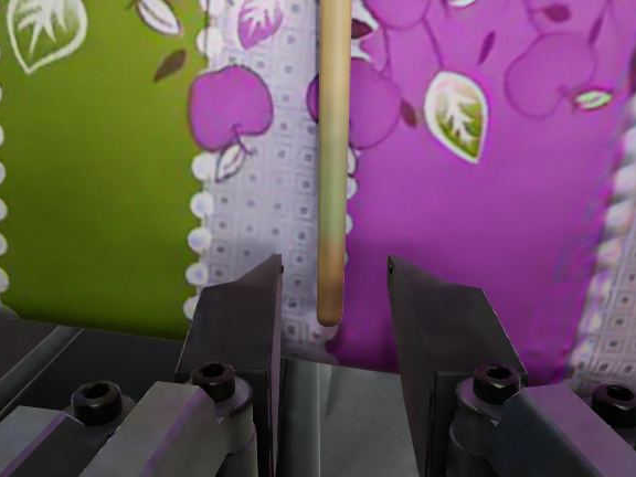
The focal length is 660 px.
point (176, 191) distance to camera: 151 millimeters
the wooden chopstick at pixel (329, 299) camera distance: 152 millimeters
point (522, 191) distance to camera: 151 millimeters
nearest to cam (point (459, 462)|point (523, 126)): point (459, 462)
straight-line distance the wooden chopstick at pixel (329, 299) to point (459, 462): 74 millimeters
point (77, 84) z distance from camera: 144 millimeters
